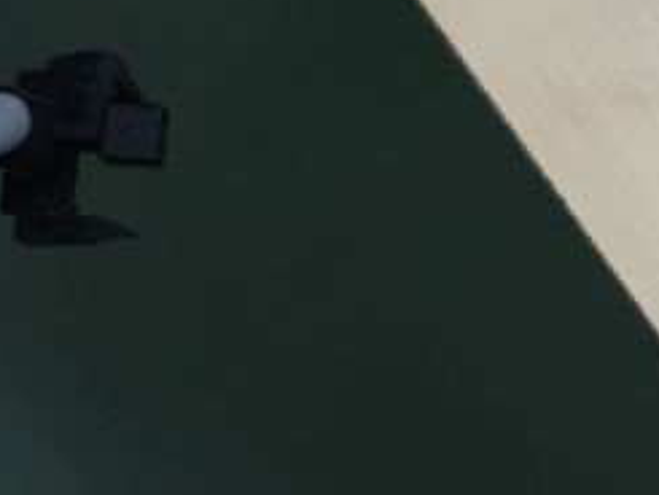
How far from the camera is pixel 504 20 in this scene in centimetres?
290.6

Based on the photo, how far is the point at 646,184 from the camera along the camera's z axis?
2.87 m

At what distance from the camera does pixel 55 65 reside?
2909 mm

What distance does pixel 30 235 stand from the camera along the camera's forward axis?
2.87m

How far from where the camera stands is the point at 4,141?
277.8cm

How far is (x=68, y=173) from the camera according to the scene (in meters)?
2.84

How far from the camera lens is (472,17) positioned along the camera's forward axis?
2.91 meters

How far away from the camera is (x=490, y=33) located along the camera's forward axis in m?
2.90

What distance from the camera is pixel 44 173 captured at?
2844mm
